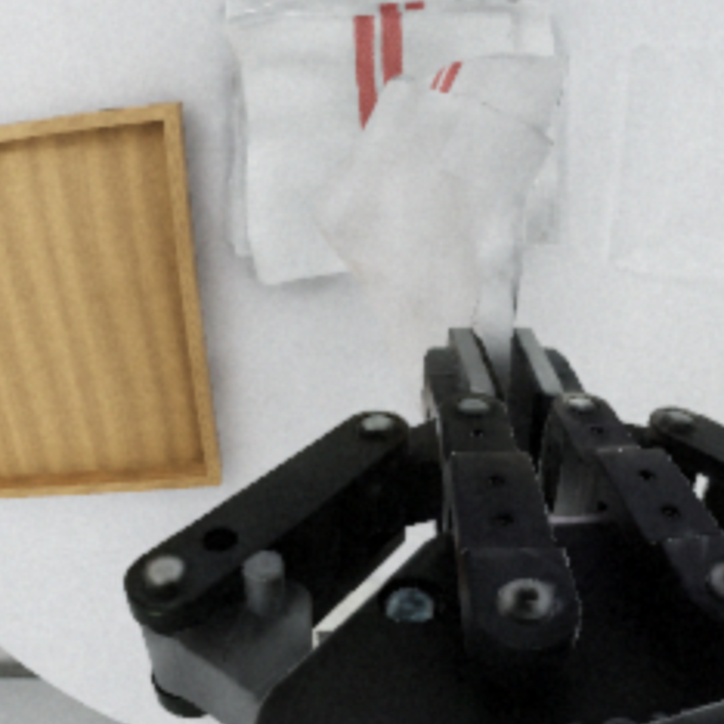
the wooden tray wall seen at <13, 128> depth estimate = 329 mm
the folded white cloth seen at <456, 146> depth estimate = 188 mm
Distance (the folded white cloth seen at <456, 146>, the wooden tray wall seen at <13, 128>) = 263 mm
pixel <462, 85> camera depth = 206 mm
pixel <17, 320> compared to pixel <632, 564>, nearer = pixel <632, 564>
